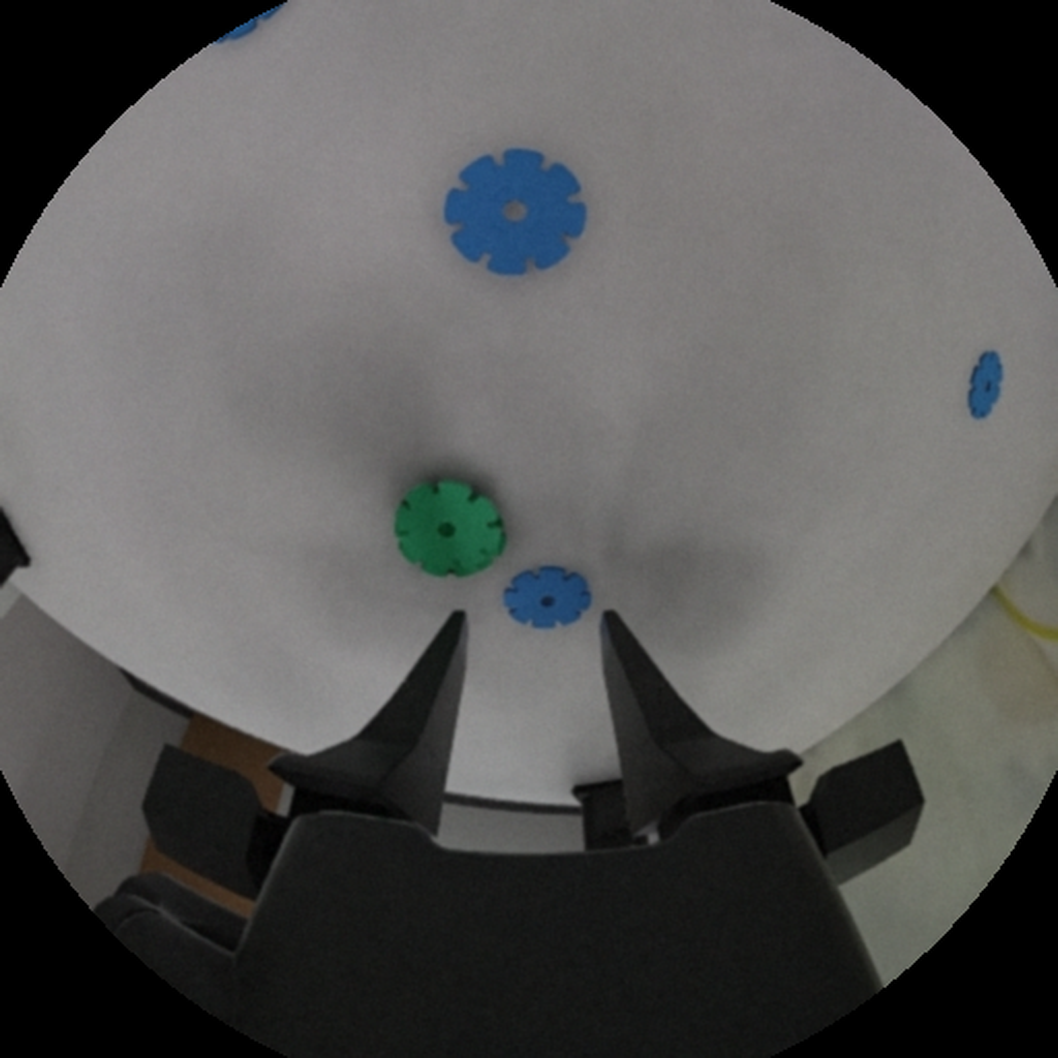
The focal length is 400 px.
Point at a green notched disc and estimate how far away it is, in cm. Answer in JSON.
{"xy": [472, 519], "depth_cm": 11.9}
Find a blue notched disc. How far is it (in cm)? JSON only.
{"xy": [474, 218], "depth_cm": 7.3}
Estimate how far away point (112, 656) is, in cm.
22.3
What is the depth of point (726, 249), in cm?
7.7
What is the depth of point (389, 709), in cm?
9.1
